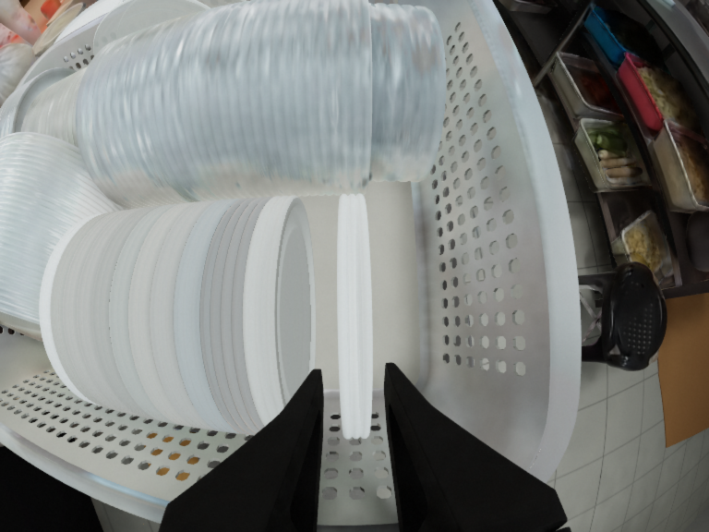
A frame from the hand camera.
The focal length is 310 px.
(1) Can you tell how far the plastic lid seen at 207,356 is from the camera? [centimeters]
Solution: It's roughly 9.6 cm from the lens.
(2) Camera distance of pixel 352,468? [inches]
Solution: Estimated at 5.1 in.
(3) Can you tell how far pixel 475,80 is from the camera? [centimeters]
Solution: I'd say 15.1 cm.
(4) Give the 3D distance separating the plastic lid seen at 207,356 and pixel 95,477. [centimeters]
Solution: I get 10.5 cm.
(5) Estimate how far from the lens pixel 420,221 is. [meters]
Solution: 0.229 m or so.
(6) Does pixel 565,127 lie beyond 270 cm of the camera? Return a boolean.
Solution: false
